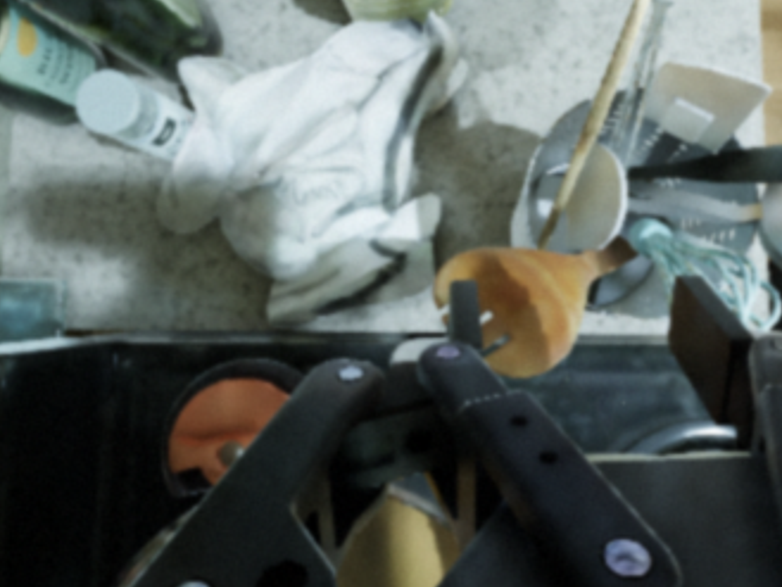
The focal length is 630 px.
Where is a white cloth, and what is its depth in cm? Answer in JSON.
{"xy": [338, 155], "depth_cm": 45.1}
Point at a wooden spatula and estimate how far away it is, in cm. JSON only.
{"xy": [616, 58], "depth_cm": 22.1}
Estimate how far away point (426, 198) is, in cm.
48.6
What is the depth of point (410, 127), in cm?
45.7
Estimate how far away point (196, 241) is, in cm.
49.8
